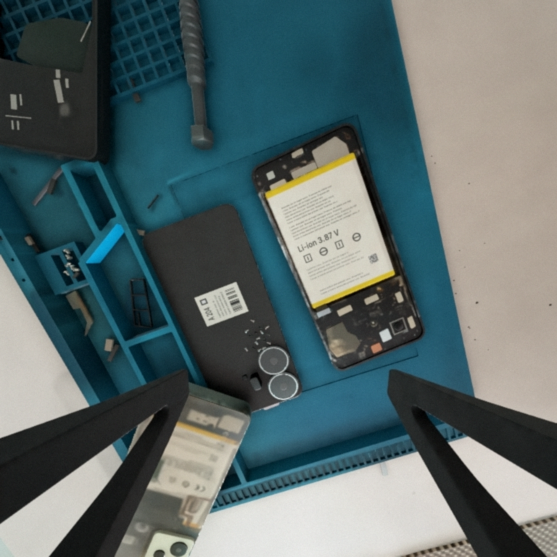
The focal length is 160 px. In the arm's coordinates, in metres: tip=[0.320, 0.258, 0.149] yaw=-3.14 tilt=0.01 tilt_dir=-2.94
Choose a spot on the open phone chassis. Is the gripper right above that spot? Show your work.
Open phone chassis: at (365, 331)
Where the gripper would land: (284, 333)
Gap right in the image ~ 0.063 m
Gap up in the image ~ 0.004 m
Image right, in the arm's axes = (cos(yaw), sin(yaw)) = (cos(-3.14), sin(-3.14)) = (-1.000, -0.002)
Image up, in the arm's axes = (-sin(yaw), cos(yaw)) = (0.002, -1.000)
Move = gap right * image right + gap up * image up = 0.063 * (-1.000, -0.002) + 0.004 * (0.002, -1.000) = (-0.063, -0.004) m
Goal = tip + move = (0.320, 0.258) + (-0.063, -0.004) = (0.257, 0.254) m
Length of the move = sqrt((-0.063)**2 + (-0.004)**2) = 0.063 m
Lined up (within 0.02 m)? 0.063 >= 0.02, so no
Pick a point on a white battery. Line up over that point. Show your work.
White battery: at (333, 207)
Where the gripper would land: (284, 333)
Gap right in the image ~ 0.033 m
Gap up in the image ~ 0.095 m
Image right, in the arm's axes = (cos(yaw), sin(yaw)) = (cos(-3.14), sin(-3.14)) = (-1.000, -0.002)
Image up, in the arm's axes = (-sin(yaw), cos(yaw)) = (0.002, -1.000)
Move = gap right * image right + gap up * image up = 0.033 * (-1.000, -0.002) + 0.095 * (0.002, -1.000) = (-0.033, -0.095) m
Goal = tip + move = (0.320, 0.258) + (-0.033, -0.095) = (0.287, 0.163) m
Length of the move = sqrt((-0.033)**2 + (-0.095)**2) = 0.101 m
Lined up before the move (within 0.02 m)? 0.101 >= 0.02, so no
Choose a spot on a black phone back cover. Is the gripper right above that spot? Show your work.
Black phone back cover: at (222, 283)
Where the gripper would land: (284, 333)
Gap right in the image ~ -0.046 m
Gap up in the image ~ 0.041 m
Image right, in the arm's axes = (cos(yaw), sin(yaw)) = (cos(-3.14), sin(-3.14)) = (-1.000, -0.002)
Image up, in the arm's axes = (-sin(yaw), cos(yaw)) = (0.002, -1.000)
Move = gap right * image right + gap up * image up = -0.046 * (-1.000, -0.002) + 0.041 * (0.002, -1.000) = (0.046, -0.041) m
Goal = tip + move = (0.320, 0.258) + (0.046, -0.041) = (0.366, 0.217) m
Length of the move = sqrt(0.046**2 + (-0.041)**2) = 0.062 m
Lined up (within 0.02 m)? 0.062 >= 0.02, so no
